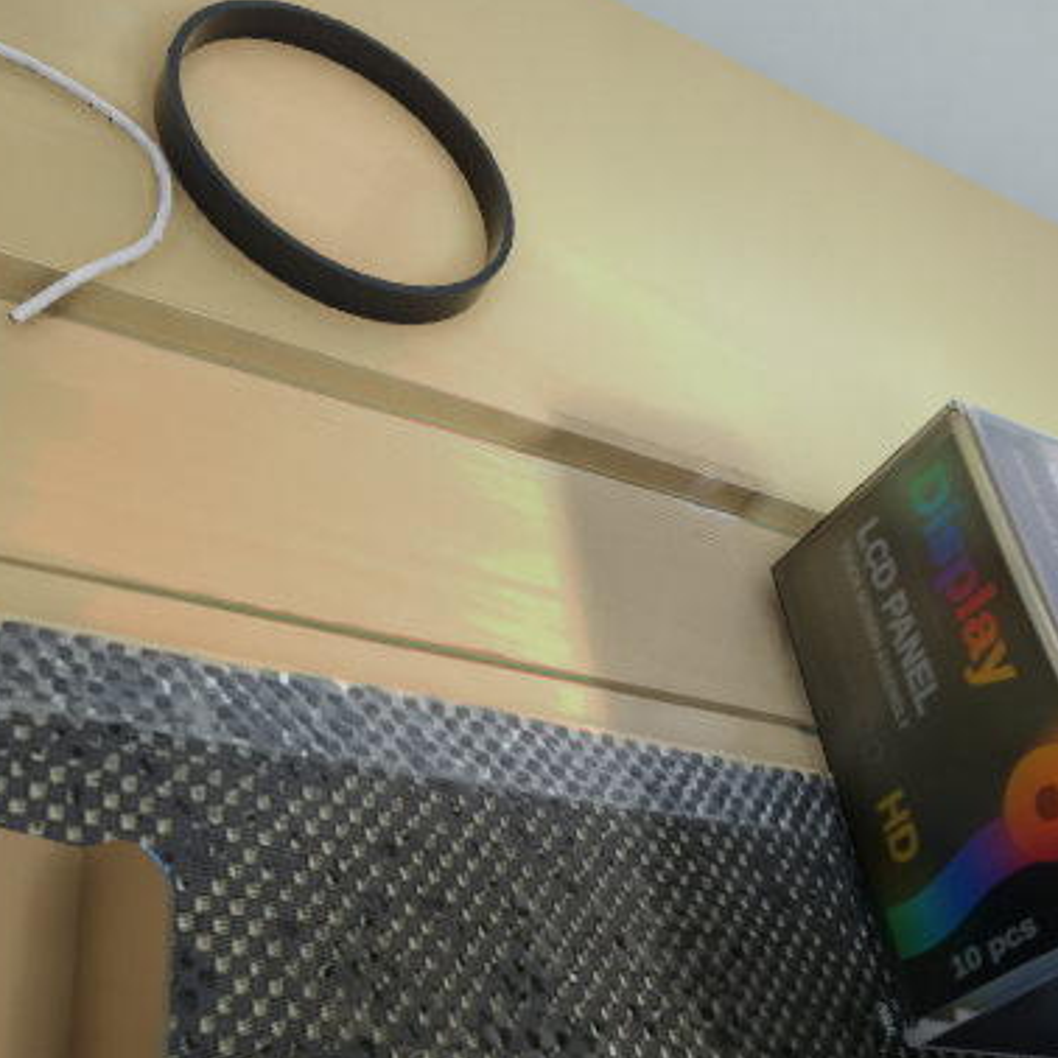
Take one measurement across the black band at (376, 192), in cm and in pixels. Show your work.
True size ≈ 13.4 cm
Edge pixels: (167, 53), (497, 273)
Size in the image = sqrt((497 - 167)^2 + (273 - 53)^2) = 397 px
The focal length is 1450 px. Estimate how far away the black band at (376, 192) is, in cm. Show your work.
Distance from the camera = focal length * true size / size in the image = 1450 * 13.4 / 397 = 48.9 cm
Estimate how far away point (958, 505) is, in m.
0.457
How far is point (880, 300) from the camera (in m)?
0.731
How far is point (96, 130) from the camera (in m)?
0.475
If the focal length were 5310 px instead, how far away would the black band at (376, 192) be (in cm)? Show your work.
Distance from the camera = focal length * true size / size in the image = 5310 * 13.4 / 397 = 179.2 cm
